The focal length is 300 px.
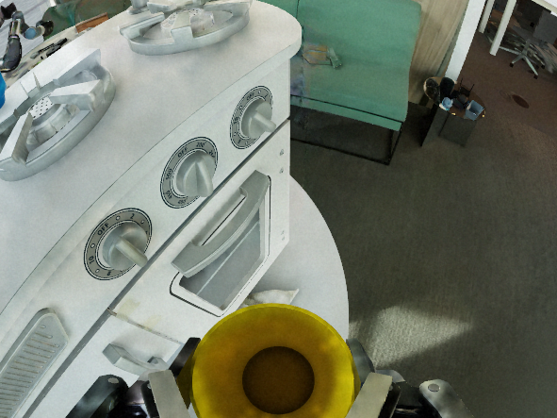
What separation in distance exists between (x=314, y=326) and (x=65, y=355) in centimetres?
19.4

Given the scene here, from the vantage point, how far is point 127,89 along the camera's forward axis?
0.658 feet

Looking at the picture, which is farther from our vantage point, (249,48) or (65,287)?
(249,48)

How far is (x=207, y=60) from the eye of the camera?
0.706 ft

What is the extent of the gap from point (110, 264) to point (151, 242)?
45 millimetres

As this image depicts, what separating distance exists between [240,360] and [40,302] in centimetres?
13.6

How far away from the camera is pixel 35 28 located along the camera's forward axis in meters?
0.941

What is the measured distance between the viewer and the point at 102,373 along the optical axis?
0.218 meters

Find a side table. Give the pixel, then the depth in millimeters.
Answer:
(441, 114), 1618 millimeters

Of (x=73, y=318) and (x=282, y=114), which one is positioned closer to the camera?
(x=73, y=318)

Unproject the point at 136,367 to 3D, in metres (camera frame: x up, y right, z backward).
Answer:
(-0.144, -0.129, -0.221)

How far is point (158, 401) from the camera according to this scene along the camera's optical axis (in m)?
0.078

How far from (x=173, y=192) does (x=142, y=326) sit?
142 millimetres

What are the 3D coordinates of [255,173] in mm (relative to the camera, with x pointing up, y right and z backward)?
(36, -23, -294)

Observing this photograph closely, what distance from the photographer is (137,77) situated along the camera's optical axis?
209 millimetres

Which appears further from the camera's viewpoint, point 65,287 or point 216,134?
point 216,134

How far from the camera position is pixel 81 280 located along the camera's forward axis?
162 mm

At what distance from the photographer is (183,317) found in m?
0.319
